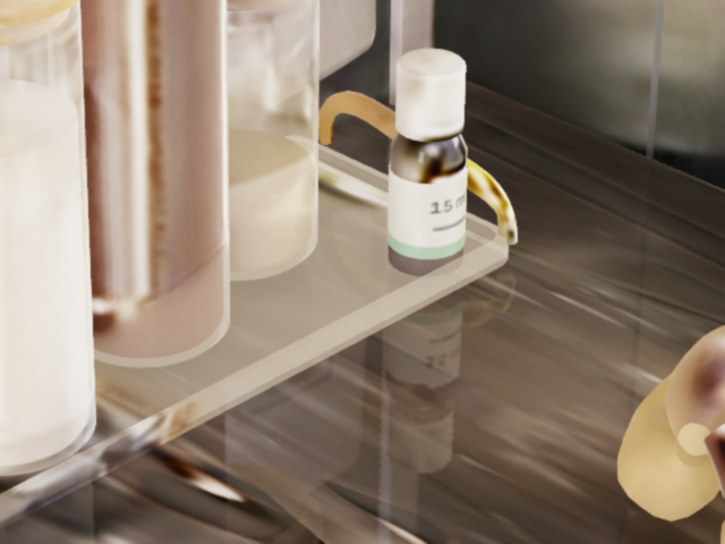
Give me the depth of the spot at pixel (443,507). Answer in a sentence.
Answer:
The camera is separated from the spot at pixel (443,507) by 85.1 cm.
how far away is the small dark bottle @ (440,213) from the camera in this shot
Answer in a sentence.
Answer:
From where the picture was taken, the small dark bottle @ (440,213) is about 95.2 cm away.
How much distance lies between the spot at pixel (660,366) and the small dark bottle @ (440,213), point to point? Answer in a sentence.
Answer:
The 3D distance between the spot at pixel (660,366) and the small dark bottle @ (440,213) comes to 9.2 cm.
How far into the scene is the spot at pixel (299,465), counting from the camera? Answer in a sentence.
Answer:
Measured from the camera, the spot at pixel (299,465) is 87.0 cm away.
